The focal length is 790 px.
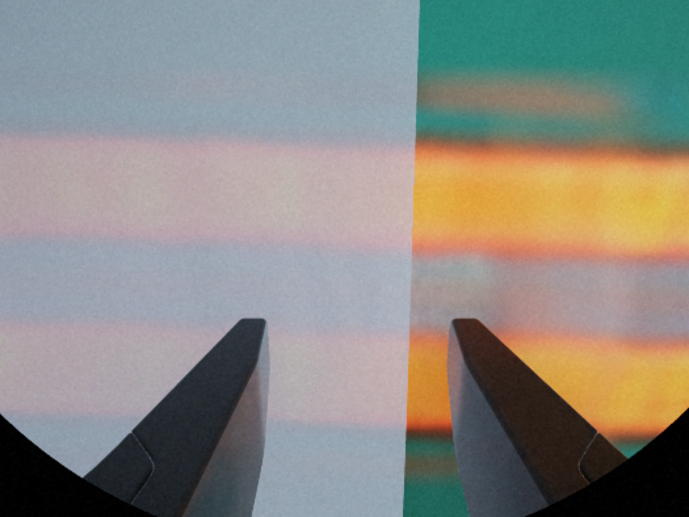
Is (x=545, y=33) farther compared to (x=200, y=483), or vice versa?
(x=545, y=33)

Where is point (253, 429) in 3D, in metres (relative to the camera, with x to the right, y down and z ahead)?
(-0.013, 0.024, 0.110)

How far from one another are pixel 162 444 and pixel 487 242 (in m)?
0.069

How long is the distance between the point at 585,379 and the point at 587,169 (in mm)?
39

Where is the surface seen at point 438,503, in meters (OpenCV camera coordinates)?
(0.018, 0.048, 0.154)

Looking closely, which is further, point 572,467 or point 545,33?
point 545,33

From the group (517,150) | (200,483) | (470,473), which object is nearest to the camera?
(200,483)

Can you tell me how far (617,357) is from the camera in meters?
0.143

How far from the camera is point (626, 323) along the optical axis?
0.141 metres

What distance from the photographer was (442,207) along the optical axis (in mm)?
134

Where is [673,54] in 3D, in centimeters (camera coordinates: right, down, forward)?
(5.2, -3.2, 12.6)

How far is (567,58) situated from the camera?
126mm

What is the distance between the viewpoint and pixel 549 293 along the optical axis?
139mm

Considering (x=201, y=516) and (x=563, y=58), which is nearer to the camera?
(x=201, y=516)

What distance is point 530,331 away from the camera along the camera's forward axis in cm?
14.2

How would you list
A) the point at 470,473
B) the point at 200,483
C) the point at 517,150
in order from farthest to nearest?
the point at 517,150 > the point at 470,473 > the point at 200,483

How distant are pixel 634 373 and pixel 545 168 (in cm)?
4.3

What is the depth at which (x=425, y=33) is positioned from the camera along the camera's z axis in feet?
0.408

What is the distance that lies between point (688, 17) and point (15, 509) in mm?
130

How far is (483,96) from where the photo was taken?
0.419ft

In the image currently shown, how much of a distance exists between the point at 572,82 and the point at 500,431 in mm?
61

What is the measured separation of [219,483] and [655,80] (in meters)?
0.091

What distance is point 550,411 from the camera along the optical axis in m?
0.097
